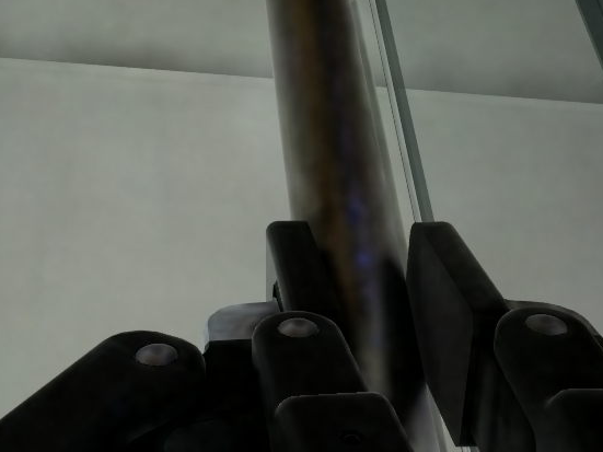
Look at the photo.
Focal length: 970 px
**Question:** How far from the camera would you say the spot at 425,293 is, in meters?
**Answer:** 0.162 meters

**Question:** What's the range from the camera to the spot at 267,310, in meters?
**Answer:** 0.140 meters

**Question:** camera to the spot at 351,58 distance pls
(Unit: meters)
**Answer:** 0.198 meters

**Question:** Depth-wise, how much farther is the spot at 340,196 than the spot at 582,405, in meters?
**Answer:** 0.071 meters

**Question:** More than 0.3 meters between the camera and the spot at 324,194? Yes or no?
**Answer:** No

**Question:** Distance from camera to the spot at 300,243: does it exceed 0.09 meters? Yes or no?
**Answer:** Yes

